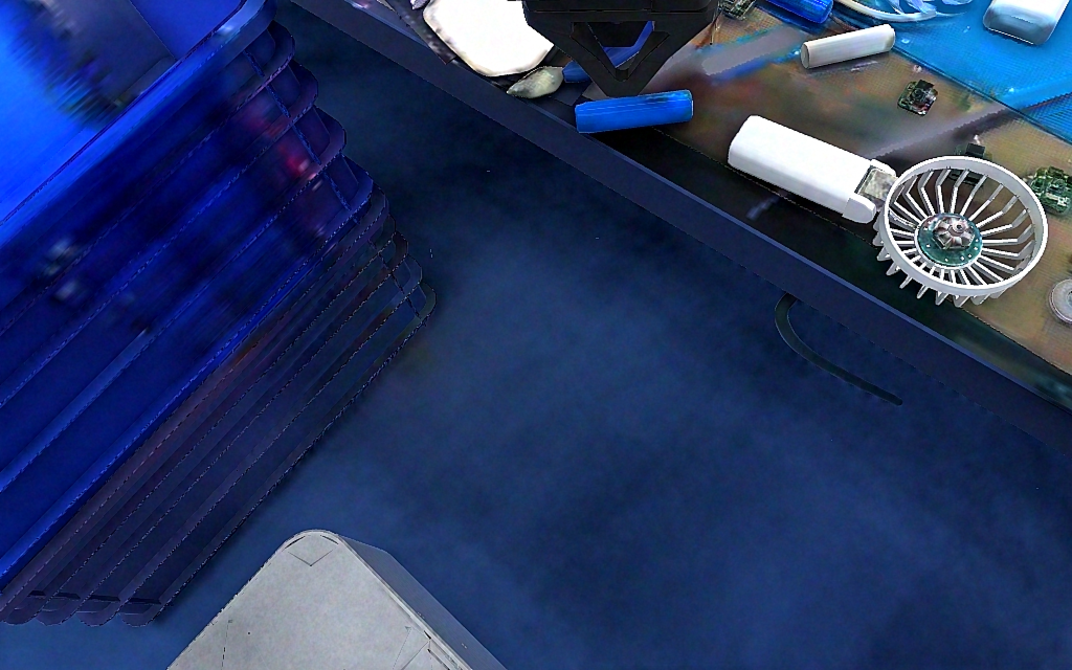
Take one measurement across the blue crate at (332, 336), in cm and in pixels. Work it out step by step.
True size: about 58.4 cm
Edge pixels: (67, 619), (408, 246)
Apparent size = sqrt((408 - 67)^2 + (619 - 246)^2) = 505 px
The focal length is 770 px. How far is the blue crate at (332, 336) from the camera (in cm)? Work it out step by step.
Depth = focal length * true size / apparent size = 770 * 58.4 / 505 = 89.0 cm
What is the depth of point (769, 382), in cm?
108.8
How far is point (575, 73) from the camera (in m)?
0.376
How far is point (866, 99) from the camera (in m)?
0.362
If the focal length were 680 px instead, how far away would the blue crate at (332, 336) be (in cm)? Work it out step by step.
Depth = focal length * true size / apparent size = 680 * 58.4 / 505 = 78.6 cm
